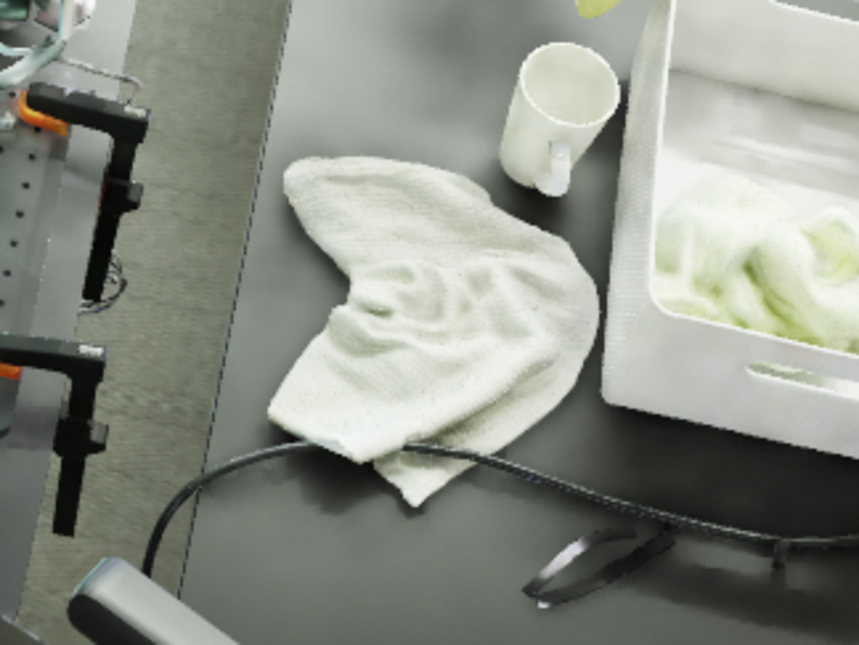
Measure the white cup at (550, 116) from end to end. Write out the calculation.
Physical size ≈ 12.4 cm
Edges: (513, 177), (591, 50)
Size in pixels = √((591 − 513)² + (177 − 50)²) = 149 px
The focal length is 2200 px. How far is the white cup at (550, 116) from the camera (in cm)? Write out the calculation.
Depth = focal length × physical size / size in pixels = 2200 × 12.4 / 149 = 183.1 cm
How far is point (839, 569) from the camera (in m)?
1.705
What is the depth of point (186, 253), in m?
2.626
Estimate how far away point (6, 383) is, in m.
1.593
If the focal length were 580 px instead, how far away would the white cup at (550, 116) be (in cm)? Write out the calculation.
Depth = focal length × physical size / size in pixels = 580 × 12.4 / 149 = 48.3 cm
